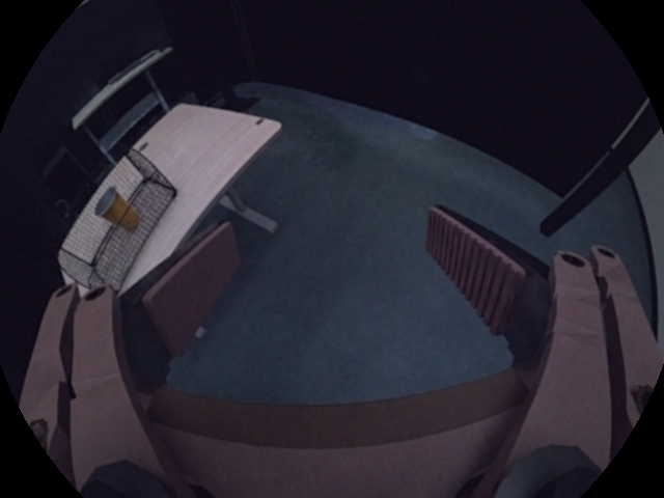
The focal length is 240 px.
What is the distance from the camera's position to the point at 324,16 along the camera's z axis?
0.846 meters

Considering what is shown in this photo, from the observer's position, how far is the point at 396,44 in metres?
0.847

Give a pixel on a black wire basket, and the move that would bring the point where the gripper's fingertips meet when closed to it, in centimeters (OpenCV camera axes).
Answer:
(117, 291), offset (-51.1, 11.2, 30.2)

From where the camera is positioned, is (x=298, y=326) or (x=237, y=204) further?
(x=237, y=204)

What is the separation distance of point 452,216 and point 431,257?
1126 millimetres

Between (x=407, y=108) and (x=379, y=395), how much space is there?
1.458 m

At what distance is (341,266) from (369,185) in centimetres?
50.0

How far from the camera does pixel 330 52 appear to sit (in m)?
1.053

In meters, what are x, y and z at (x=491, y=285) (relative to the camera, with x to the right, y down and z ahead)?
(0.041, 0.010, 0.053)

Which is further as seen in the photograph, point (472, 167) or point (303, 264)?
point (472, 167)

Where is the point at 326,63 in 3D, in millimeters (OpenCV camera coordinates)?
(-34, -1094, 1139)

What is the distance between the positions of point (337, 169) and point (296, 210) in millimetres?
356

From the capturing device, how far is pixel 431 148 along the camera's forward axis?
55.75 inches

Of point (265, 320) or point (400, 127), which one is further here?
point (400, 127)

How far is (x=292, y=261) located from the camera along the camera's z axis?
1.143 meters

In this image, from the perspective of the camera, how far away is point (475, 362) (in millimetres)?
891

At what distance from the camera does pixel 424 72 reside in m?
0.916

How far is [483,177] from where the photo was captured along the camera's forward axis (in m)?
1.308
